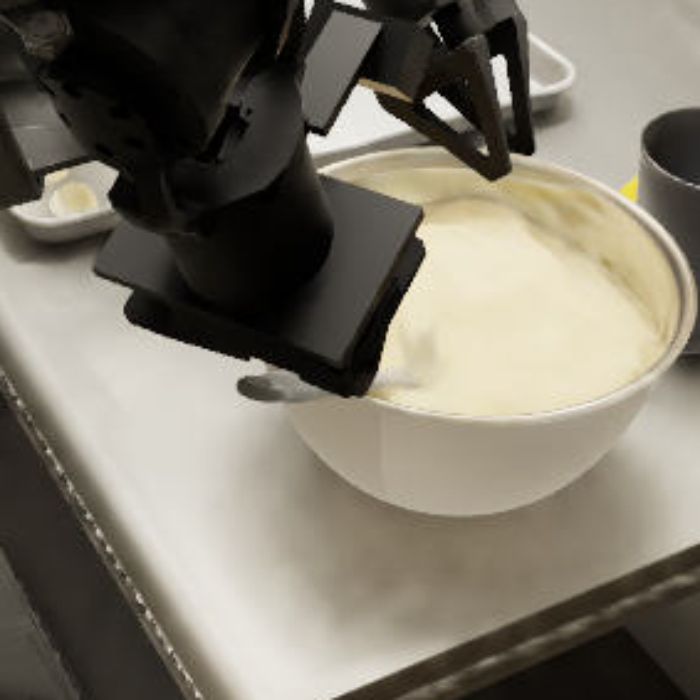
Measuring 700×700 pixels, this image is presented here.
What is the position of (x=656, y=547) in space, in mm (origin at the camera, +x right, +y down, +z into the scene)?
(164, 106, 777)

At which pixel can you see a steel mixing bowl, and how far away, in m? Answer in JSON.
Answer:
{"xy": [448, 456], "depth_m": 0.689}

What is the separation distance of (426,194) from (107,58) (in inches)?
18.78

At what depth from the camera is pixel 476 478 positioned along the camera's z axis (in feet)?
2.305

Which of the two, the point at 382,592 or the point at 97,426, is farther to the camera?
the point at 97,426

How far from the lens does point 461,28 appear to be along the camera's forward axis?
0.795 metres

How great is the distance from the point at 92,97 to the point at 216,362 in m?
0.500

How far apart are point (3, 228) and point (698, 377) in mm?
464

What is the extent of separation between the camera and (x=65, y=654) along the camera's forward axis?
1.509 meters

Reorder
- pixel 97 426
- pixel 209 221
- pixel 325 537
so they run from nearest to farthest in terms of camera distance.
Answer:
pixel 209 221
pixel 325 537
pixel 97 426

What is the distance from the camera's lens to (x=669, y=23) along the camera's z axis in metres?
1.247

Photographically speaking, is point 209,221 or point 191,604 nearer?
point 209,221

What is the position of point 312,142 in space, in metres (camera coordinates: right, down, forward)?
(-0.027, -0.152, 1.074)

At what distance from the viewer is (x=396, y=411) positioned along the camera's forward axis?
66.6 centimetres

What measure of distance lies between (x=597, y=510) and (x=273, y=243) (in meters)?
0.381

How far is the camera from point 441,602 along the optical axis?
0.741m

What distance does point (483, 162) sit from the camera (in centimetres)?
81.8

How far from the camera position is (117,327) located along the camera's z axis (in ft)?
2.958
